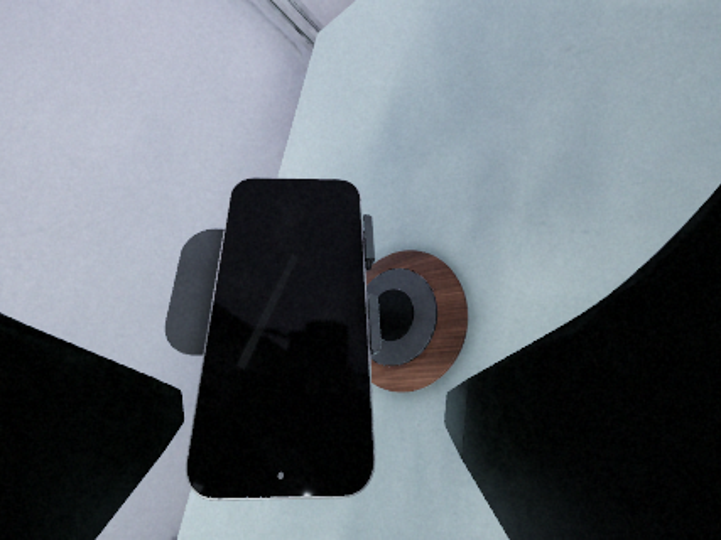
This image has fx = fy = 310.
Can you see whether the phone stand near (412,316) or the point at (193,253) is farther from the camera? the phone stand near (412,316)
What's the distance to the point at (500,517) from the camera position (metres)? about 0.070 metres
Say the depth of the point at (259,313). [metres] about 0.133 metres
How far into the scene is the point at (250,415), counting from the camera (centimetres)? about 11.6 centimetres
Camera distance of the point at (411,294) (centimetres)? about 19.9 centimetres
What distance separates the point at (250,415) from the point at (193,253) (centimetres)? about 8.6 centimetres
